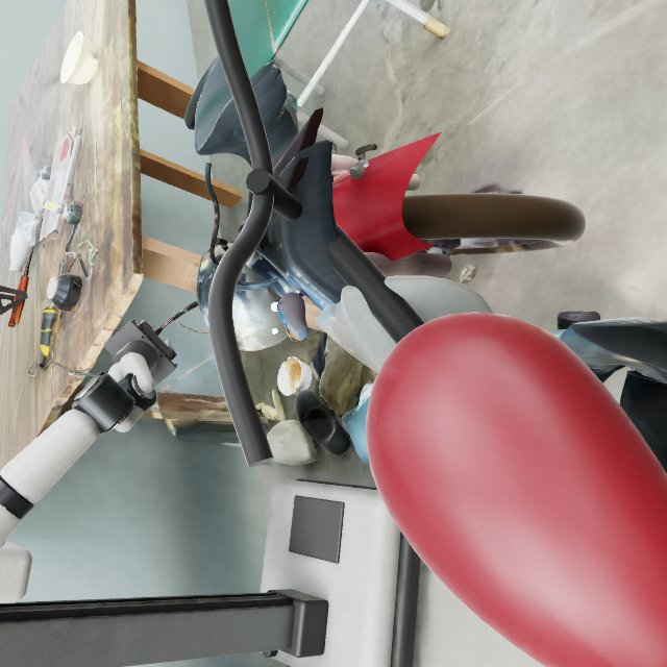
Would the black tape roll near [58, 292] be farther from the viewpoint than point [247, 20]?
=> No
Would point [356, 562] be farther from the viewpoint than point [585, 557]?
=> Yes
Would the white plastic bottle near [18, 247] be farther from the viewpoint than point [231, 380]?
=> Yes
